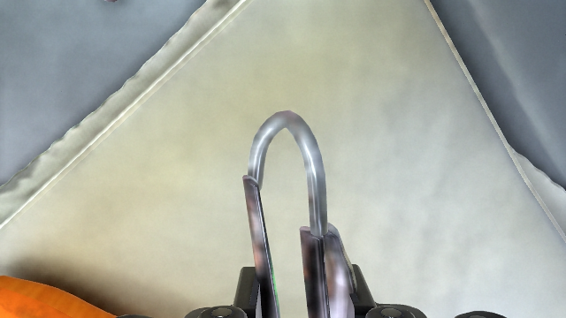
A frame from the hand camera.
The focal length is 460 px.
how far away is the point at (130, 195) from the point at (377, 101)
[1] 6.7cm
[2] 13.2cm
[2] 13.2cm

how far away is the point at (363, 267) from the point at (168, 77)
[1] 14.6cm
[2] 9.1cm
[1] 14.6cm

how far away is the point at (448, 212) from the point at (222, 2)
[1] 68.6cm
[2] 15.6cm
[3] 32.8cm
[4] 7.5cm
[2] 15.6cm

